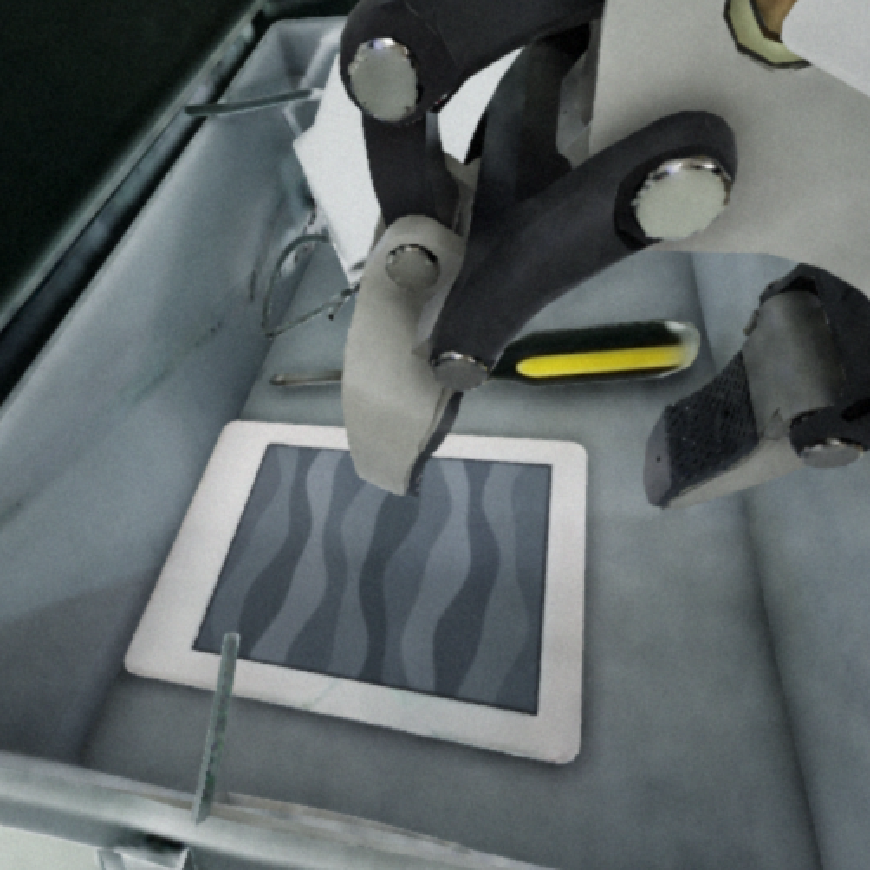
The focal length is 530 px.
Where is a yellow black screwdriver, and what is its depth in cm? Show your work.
Position in the image: (586, 364)
Endpoints: (587, 325), (593, 382)
Size in the image = sqrt((593 - 587)^2 + (382 - 325)^2) = 57 px
Actual size: about 2.4 cm
Distance = focal length * actual size / size in the image = 530 * 2.4 / 57 = 22.3 cm
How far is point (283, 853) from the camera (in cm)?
8.4
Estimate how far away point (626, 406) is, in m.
0.23
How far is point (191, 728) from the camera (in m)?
0.19
